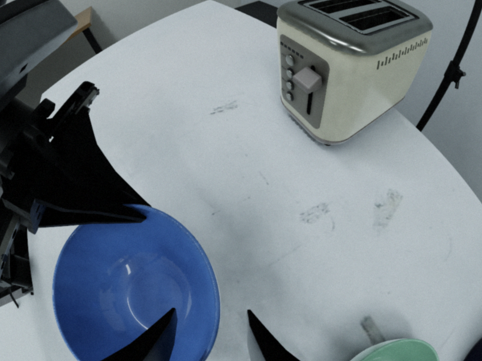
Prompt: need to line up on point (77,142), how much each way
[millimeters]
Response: Left: 81 mm, up: 95 mm.

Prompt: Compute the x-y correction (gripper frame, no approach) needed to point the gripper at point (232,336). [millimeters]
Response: Right: 16 mm, down: 134 mm.

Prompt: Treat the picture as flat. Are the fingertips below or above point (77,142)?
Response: Below.

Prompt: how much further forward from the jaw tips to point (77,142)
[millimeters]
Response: Approximately 23 mm.

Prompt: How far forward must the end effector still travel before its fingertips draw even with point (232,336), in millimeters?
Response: Approximately 96 mm.

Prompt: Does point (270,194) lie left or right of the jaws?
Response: Right.

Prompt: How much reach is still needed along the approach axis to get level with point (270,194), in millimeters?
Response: Approximately 202 mm.

